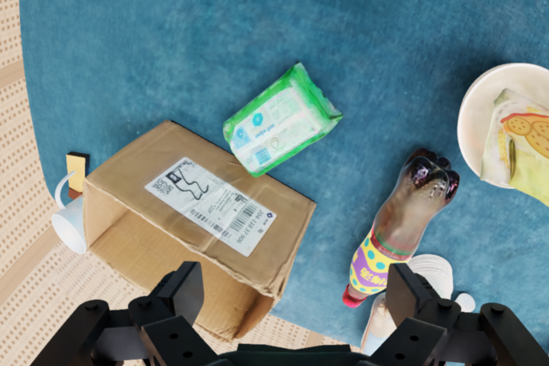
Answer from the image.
Question: sideways move needed to align with the green wet wipes packet at <277, 116>?
Answer: Left: 1.9 cm.

Question: In gripper-forward terms, how far away is the cardboard box at <142, 186> from the tips?
Answer: ~18.5 cm.

Question: How far must I push the gripper forward so the fingertips line up with the snack bag at <546, 152>?
Answer: ~8.5 cm.

Question: What horizontal-and-vertical displacement aligns the gripper with the cardboard box at <142, 186>?
Answer: Left: 16.5 cm and up: 1.3 cm.

Question: Measure how far the point at <287, 133> is from the gripper's fingertips.
Answer: ~22.0 cm.

Question: From the hand camera, give the snack bag at <546, 152>'s vertical offset from the gripper centerline.
Answer: Up: 6.1 cm.

